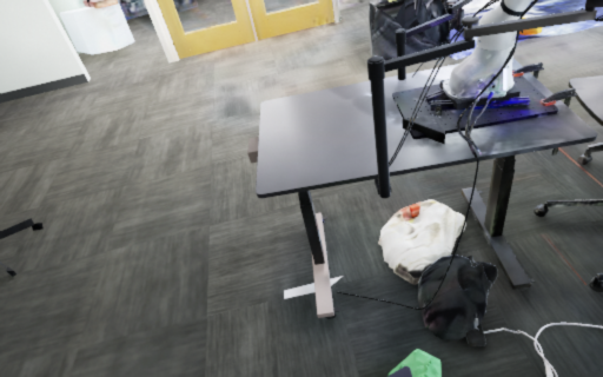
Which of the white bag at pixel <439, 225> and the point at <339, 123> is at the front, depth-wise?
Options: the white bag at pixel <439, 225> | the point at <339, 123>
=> the point at <339, 123>
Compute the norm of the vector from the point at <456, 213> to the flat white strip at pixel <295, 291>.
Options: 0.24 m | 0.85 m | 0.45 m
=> 0.85 m
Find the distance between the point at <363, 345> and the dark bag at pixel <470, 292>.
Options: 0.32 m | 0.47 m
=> 0.47 m
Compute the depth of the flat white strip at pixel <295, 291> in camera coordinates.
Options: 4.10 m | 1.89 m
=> 1.89 m
